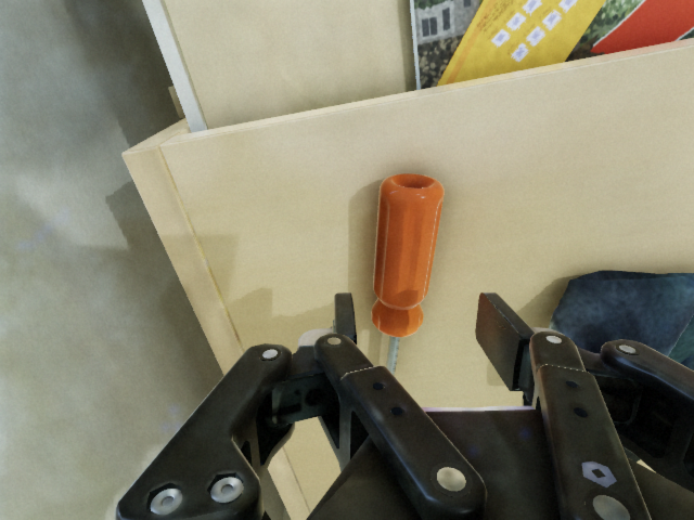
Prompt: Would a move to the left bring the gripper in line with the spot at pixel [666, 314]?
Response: Nope.

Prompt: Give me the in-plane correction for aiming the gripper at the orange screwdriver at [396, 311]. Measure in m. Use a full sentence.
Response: Centering the claw on the orange screwdriver at [396, 311] means moving it 0.001 meters to the left and 0.020 meters down.

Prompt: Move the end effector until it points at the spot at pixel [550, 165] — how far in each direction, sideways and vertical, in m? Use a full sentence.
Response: You point straight at the spot at pixel [550, 165] after moving 0.074 meters to the right and 0.056 meters up.

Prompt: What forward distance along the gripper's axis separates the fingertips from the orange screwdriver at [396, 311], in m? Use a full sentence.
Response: The orange screwdriver at [396, 311] lies ahead of the gripper tips, along the gripper axis, by 0.039 meters.

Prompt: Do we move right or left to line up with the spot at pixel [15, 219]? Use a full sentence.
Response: Compared with the jaws, the spot at pixel [15, 219] is off to the left.

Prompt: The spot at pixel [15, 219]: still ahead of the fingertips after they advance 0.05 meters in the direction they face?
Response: Yep.

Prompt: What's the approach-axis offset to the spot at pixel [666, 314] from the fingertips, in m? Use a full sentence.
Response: Ignoring sideways offset, the spot at pixel [666, 314] is ahead of the fingertips along the gripper's pointing direction by 0.040 meters.

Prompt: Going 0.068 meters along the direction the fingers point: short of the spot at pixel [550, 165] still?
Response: Nope.

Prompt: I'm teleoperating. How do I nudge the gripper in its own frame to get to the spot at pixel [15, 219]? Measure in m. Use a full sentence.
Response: It's 0.226 meters to the left, 0.021 meters up and 0.086 meters forward in the gripper's frame.

